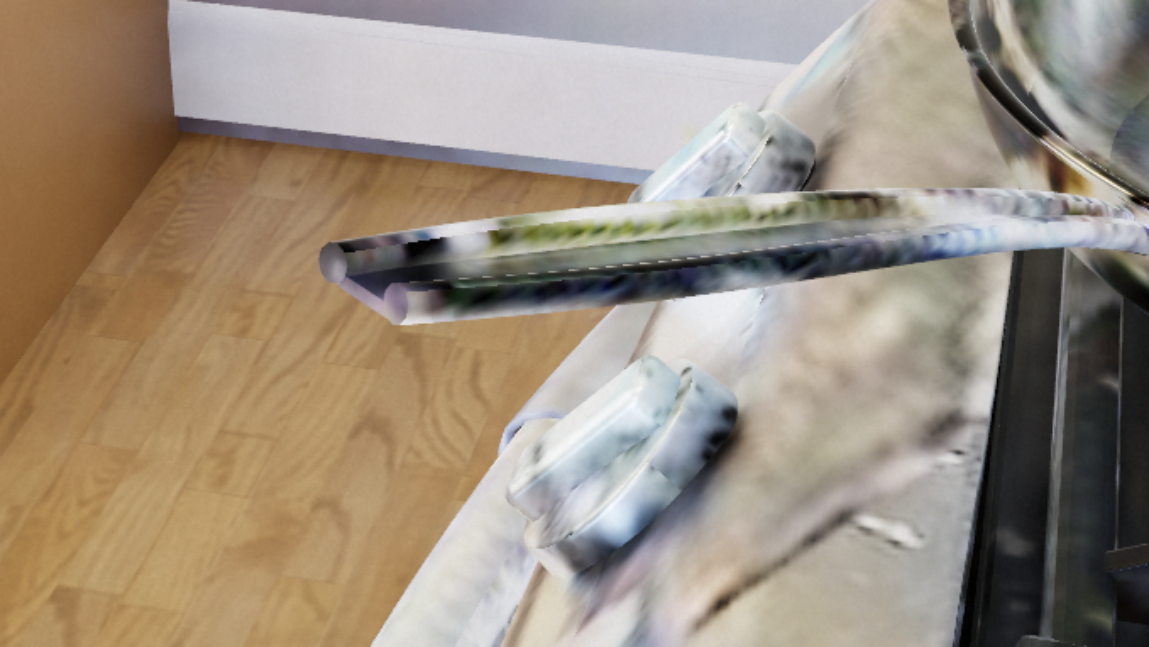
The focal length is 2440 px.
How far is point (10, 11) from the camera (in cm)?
214.8
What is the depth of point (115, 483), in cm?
210.8
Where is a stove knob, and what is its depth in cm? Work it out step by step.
Position in the image: (669, 422)
Opposite edges: (524, 536), (718, 381)
Size in the image = sqrt((718 - 524)^2 + (536 - 381)^2) = 248 px
Real size: about 5.6 cm
Distance = focal length * real size / size in the image = 2440 * 5.6 / 248 = 55.1 cm
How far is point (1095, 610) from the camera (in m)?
0.464
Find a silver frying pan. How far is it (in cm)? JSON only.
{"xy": [1048, 55], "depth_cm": 60.6}
